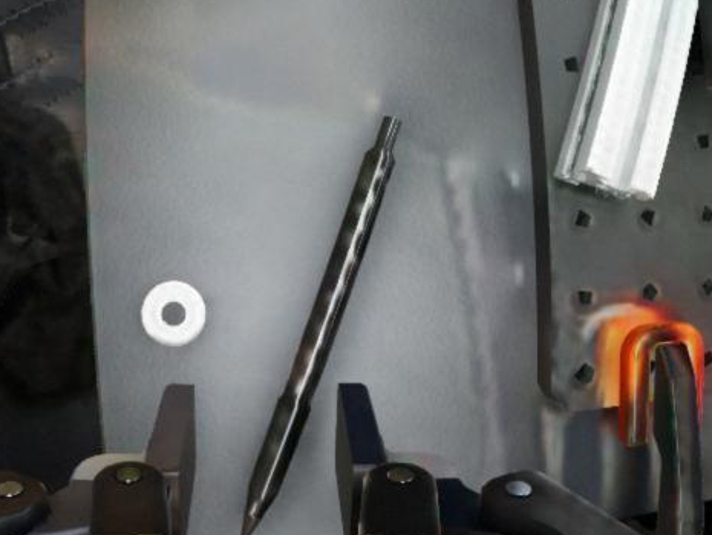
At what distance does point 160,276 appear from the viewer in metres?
0.234

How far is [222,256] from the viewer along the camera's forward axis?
0.236 metres

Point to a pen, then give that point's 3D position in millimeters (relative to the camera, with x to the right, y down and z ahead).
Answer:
[303, 388], at (-16, 37, 230)

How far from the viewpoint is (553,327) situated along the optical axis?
24.0cm

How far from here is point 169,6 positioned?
23.1 centimetres

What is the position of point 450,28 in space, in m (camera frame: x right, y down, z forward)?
(0.033, -0.080, 0.244)

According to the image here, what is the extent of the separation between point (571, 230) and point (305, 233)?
0.284ft

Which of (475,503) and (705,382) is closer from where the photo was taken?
(475,503)

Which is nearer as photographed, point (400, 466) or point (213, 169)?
point (400, 466)

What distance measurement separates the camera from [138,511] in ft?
0.339

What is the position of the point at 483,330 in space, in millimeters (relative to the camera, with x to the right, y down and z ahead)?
(43, 21, 249)

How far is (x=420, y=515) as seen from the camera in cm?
10.7

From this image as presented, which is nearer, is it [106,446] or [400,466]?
[400,466]

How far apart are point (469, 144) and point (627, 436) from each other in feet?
0.362

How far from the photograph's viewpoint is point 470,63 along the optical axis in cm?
24.6

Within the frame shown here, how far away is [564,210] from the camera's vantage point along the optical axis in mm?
238

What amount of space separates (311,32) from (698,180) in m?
0.143

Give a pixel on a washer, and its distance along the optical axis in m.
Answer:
(169,334), 0.232 m

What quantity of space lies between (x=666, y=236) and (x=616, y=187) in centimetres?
3.8
